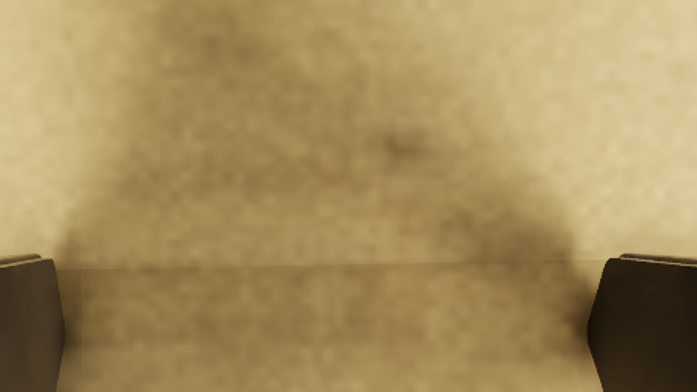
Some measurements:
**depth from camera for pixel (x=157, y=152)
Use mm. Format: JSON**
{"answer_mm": 107}

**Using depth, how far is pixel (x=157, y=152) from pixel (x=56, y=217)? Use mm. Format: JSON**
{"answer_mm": 13}

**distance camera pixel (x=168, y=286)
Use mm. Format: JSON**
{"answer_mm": 111}

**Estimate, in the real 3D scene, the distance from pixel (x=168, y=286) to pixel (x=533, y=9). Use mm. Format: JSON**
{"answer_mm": 47}

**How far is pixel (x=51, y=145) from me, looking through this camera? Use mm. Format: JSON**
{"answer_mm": 106}

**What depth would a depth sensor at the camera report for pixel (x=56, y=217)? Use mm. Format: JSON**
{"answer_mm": 108}

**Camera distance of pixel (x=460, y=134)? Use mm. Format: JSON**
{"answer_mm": 109}

